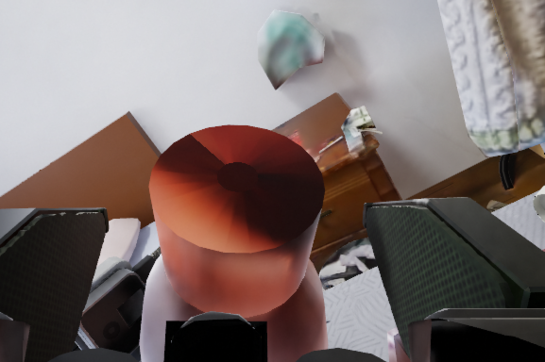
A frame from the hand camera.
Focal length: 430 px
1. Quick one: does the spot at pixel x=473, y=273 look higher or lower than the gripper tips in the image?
lower
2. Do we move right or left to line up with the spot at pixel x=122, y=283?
left
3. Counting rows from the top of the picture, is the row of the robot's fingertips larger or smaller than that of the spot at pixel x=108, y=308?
smaller
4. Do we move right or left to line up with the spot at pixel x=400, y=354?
right
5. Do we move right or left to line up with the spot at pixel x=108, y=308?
left
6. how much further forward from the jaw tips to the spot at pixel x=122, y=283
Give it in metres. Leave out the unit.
0.121
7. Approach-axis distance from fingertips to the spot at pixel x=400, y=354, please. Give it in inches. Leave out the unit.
2.5
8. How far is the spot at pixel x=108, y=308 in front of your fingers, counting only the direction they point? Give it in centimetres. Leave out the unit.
11.2
